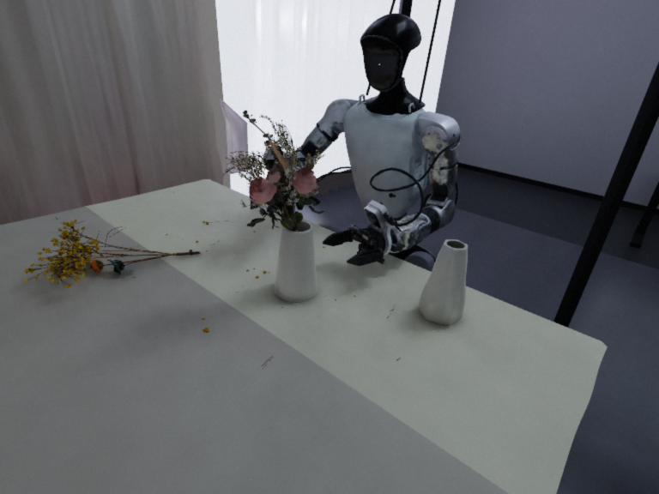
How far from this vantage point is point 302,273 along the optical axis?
71.0 cm

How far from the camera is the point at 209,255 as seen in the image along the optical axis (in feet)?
2.86

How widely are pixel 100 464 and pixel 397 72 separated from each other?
2.842 ft

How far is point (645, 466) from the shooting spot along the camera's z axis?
1.34 metres

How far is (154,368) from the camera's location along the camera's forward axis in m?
0.56

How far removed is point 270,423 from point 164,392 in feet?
0.51

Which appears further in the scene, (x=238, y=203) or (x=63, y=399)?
(x=238, y=203)

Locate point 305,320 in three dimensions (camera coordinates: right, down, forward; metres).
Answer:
(-0.041, 0.129, 0.687)

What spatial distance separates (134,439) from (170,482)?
0.08 meters

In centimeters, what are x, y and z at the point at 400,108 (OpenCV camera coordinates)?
(16.8, -33.0, 93.1)

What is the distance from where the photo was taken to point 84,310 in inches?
26.48

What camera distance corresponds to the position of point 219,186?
1.28 meters

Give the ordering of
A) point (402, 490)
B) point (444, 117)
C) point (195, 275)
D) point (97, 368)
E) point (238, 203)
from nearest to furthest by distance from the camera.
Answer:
point (402, 490) → point (97, 368) → point (195, 275) → point (444, 117) → point (238, 203)

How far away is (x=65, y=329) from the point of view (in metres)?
0.63

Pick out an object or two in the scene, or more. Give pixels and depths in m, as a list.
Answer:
- flower bouquet (117, 262): 0.770 m
- white vase (451, 295): 0.676 m

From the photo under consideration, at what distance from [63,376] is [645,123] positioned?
5.121ft

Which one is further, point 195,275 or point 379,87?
point 379,87

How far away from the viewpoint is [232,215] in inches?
42.32
